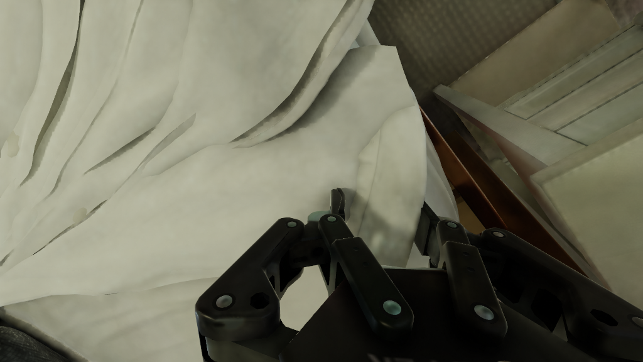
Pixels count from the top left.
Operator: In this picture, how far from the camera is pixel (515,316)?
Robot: 81 millimeters.
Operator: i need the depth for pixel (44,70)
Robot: 186 millimeters.
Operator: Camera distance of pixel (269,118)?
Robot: 161 millimeters.
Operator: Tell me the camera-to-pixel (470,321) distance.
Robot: 71 millimeters.
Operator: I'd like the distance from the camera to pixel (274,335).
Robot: 77 millimeters.
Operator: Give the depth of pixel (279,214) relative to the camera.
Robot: 183 millimeters.
